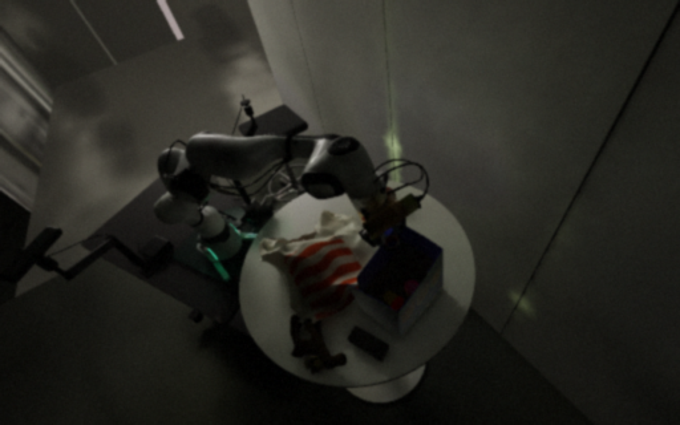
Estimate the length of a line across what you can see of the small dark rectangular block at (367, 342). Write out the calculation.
Actual size ~ 12.7 cm
Edge pixels: (350, 332), (386, 354)
Size in pixels = sqrt((386 - 350)**2 + (354 - 332)**2) = 42 px
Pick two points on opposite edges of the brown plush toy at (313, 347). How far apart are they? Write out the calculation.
Actual size ~ 20.9 cm
Edge pixels: (291, 316), (328, 369)
Size in pixels = sqrt((328 - 291)**2 + (369 - 316)**2) = 65 px
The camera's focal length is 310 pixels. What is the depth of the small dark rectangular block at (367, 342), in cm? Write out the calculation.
Distance from the camera = focal length * actual size / size in pixels = 310 * 12.7 / 42 = 93.7 cm
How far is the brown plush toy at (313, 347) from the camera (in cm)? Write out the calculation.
Distance from the camera = focal length * actual size / size in pixels = 310 * 20.9 / 65 = 99.7 cm
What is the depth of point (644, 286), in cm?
97.8
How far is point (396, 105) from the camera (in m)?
1.63
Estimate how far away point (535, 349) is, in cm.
168.2
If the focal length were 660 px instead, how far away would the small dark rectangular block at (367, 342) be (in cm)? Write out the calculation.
Distance from the camera = focal length * actual size / size in pixels = 660 * 12.7 / 42 = 199.6 cm
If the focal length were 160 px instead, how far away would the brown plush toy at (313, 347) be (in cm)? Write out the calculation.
Distance from the camera = focal length * actual size / size in pixels = 160 * 20.9 / 65 = 51.4 cm
